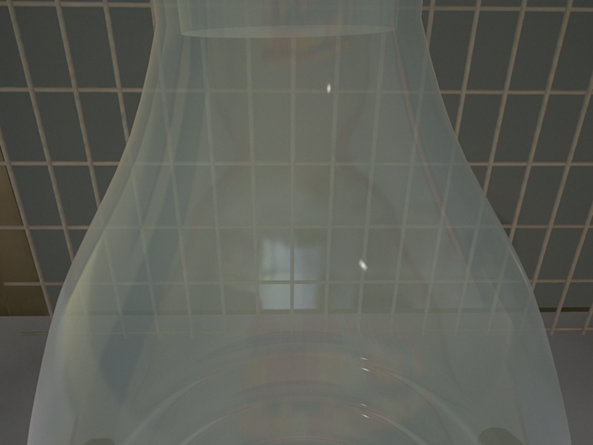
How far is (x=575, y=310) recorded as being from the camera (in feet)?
1.58

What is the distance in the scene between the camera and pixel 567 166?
360 millimetres

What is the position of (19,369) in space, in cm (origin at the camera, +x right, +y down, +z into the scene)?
(-24.4, 12.9, 38.9)

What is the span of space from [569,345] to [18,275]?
0.54m

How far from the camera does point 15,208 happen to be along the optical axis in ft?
1.32

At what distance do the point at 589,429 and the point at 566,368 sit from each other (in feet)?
0.22

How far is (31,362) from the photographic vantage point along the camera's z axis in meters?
0.40

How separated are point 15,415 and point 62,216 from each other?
0.522 ft

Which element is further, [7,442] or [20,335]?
[20,335]

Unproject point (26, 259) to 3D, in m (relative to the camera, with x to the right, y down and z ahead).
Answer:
(-0.260, 0.035, 0.427)

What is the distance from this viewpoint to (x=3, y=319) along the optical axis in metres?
0.45

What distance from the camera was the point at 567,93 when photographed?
33.7 centimetres

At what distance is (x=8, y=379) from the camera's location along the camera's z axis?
0.38 metres

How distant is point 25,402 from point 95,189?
0.18 metres

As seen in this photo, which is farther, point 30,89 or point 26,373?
point 26,373

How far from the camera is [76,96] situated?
32.6 cm

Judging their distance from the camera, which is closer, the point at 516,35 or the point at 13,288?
the point at 516,35

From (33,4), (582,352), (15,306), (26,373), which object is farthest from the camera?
(15,306)

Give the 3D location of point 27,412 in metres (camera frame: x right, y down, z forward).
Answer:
(-0.211, 0.150, 0.348)

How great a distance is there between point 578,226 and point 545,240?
30 millimetres

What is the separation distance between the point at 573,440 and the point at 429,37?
1.032ft

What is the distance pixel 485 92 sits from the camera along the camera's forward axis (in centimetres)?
33.5

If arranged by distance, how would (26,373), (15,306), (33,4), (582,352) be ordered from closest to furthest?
(33,4) → (26,373) → (582,352) → (15,306)
